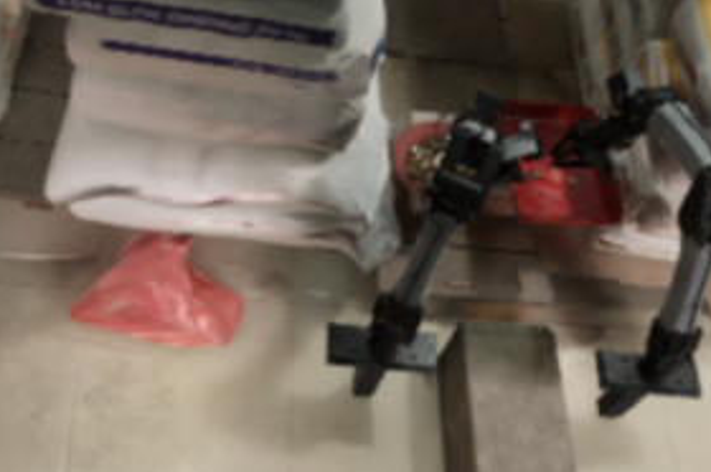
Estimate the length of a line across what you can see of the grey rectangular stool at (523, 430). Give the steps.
Actual size: about 25.1 cm
Endpoints: (441, 437), (568, 427)
Size in the image = sqrt((568 - 441)^2 + (437 - 427)^2) = 127 px
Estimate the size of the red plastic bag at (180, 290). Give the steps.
Actual size: about 28.7 cm
Endpoints: (104, 272), (243, 306)
Size in the image = sqrt((243 - 104)^2 + (306 - 272)^2) = 143 px
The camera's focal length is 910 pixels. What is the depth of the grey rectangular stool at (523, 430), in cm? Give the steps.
Depth = focal length * actual size / size in the image = 910 * 25.1 / 127 = 179.9 cm
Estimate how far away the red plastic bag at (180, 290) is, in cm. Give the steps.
Depth = focal length * actual size / size in the image = 910 * 28.7 / 143 = 182.6 cm
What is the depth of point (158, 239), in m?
1.82
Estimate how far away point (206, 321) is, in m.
1.79
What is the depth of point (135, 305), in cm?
174.2
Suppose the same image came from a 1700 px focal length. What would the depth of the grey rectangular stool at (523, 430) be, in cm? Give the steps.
Depth = focal length * actual size / size in the image = 1700 * 25.1 / 127 = 336.0 cm
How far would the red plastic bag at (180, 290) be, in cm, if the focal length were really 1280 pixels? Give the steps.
Depth = focal length * actual size / size in the image = 1280 * 28.7 / 143 = 256.9 cm
